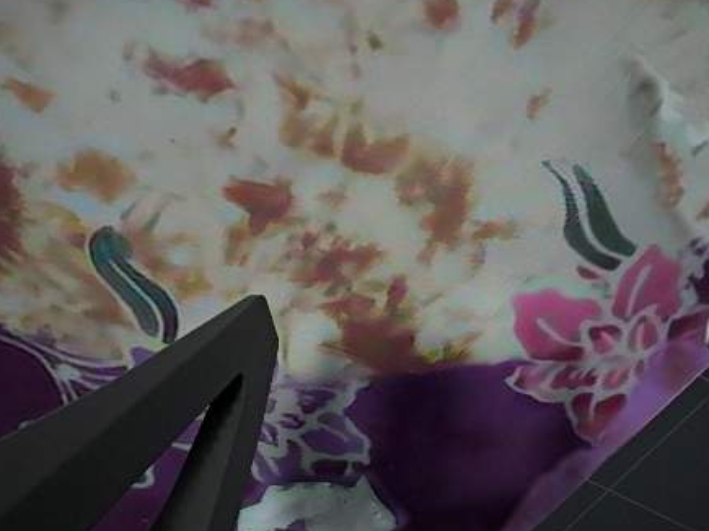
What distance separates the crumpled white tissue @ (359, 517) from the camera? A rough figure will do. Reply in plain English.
Looks like 24 centimetres.
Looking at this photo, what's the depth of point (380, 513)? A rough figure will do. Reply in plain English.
It's 24 centimetres away.
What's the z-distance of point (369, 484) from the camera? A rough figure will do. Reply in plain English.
24 centimetres, roughly.
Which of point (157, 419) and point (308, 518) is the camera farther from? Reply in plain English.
point (308, 518)
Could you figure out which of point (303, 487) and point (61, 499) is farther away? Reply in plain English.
My answer is point (303, 487).
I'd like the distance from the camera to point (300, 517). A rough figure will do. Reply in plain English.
Around 24 centimetres.
